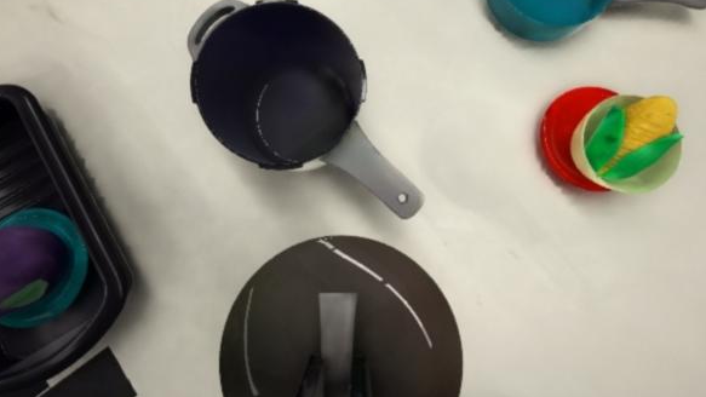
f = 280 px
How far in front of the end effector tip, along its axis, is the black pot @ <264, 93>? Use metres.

Approximately 0.135 metres.

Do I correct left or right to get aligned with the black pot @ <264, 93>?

Left, that's it.

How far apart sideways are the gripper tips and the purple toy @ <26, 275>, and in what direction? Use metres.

Maybe 0.239 metres to the left.

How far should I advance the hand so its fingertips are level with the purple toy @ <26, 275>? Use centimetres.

Still 8.5 centimetres.

